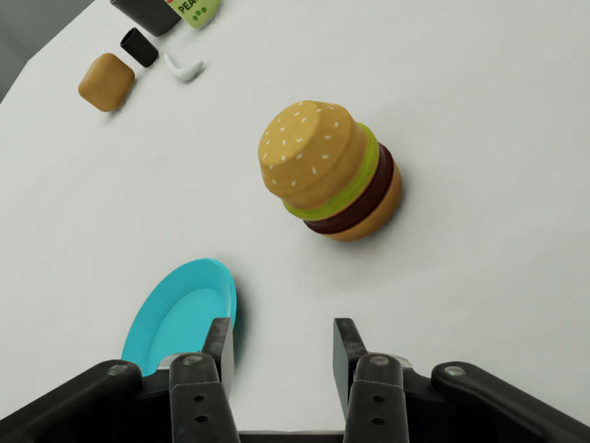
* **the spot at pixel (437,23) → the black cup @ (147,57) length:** 415 mm
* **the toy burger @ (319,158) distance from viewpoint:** 208 mm
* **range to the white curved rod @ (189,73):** 492 mm
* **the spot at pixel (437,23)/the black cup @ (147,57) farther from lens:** the black cup @ (147,57)
